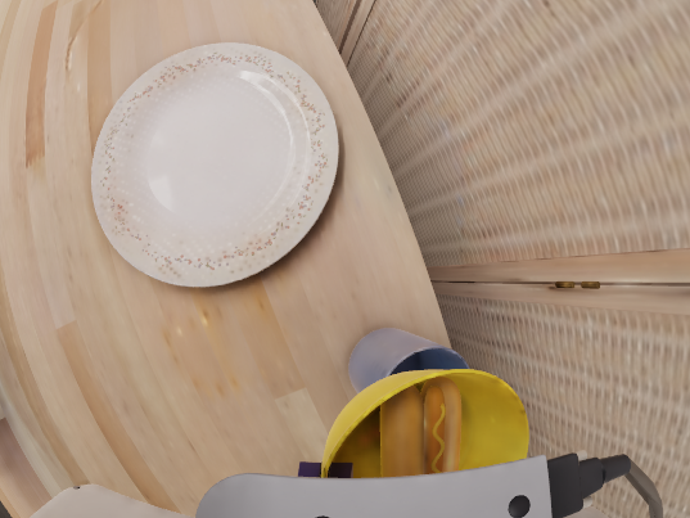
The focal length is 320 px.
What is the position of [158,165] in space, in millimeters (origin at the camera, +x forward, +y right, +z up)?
(271, -188, 97)

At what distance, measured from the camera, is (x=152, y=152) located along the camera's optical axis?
0.886 feet

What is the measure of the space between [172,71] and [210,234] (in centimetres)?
19.2

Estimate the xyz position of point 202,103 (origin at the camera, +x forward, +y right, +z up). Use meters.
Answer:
(0.283, -0.150, 0.166)

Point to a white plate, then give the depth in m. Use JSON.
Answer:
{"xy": [183, 178], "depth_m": 0.277}

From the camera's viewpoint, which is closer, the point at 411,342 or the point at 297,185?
the point at 411,342

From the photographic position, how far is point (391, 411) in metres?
0.140

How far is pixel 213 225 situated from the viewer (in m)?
0.281

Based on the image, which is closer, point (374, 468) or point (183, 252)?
point (374, 468)

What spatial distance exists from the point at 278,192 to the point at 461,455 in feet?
0.886

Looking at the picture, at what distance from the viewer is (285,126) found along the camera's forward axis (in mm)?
299

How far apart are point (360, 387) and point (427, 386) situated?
10.9cm

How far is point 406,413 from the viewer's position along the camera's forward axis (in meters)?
0.138

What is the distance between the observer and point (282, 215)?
28.7cm

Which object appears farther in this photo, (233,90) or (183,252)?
(233,90)

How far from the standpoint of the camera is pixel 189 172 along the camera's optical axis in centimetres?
27.8

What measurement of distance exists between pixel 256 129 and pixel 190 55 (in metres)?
0.124

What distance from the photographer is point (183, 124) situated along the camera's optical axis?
0.913 feet
